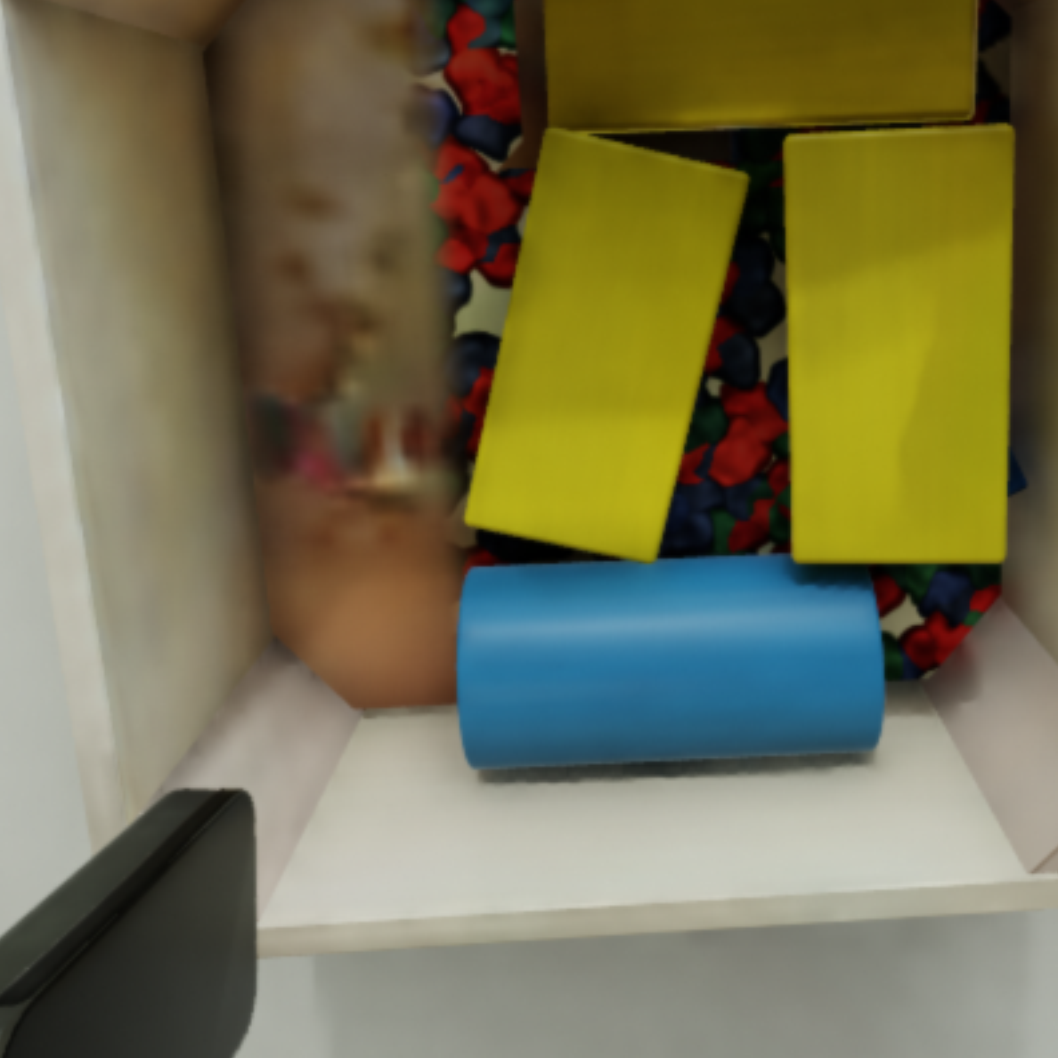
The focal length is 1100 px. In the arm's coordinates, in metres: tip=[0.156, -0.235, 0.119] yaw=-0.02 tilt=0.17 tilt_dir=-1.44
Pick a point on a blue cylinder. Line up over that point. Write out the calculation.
Blue cylinder: pixel (749, 615)
Going straight down, the gripper lands at: (653, 639)
Offset right in the image ≈ 0.014 m
Offset up in the image ≈ 0.003 m
Image right, in the arm's axes = (cos(yaw), sin(yaw)) = (cos(-0.02), sin(-0.02)) = (1.000, -0.020)
Image up, in the arm's axes = (-sin(yaw), cos(yaw)) = (0.020, 1.000)
Move = offset right · image right + offset up · image up = 0.014 · (1.000, -0.020) + 0.003 · (0.020, 1.000) = (0.014, 0.003) m
Target = tip + move = (0.156, -0.235) + (0.014, 0.003) = (0.170, -0.232) m
Length of the move = √(0.014² + 0.003²) = 0.014 m
Lined up already (within 0.02 m)? 0.014 < 0.02, so yes
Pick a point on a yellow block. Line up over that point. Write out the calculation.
Yellow block: pixel (912, 455)
Going straight down, the gripper lands at: (653, 639)
Offset right in the image ≈ 0.035 m
Offset up in the image ≈ 0.027 m
Image right, in the arm's axes = (cos(yaw), sin(yaw)) = (cos(-0.02), sin(-0.02)) = (1.000, -0.020)
Image up, in the arm's axes = (-sin(yaw), cos(yaw)) = (0.020, 1.000)
Move = offset right · image right + offset up · image up = 0.035 · (1.000, -0.020) + 0.027 · (0.020, 1.000) = (0.036, 0.026) m
Target = tip + move = (0.156, -0.235) + (0.036, 0.026) = (0.192, -0.209) m
Length of the move = √(0.036² + 0.026²) = 0.044 m
Lined up already (within 0.02 m)? 0.044 ≥ 0.02, so no
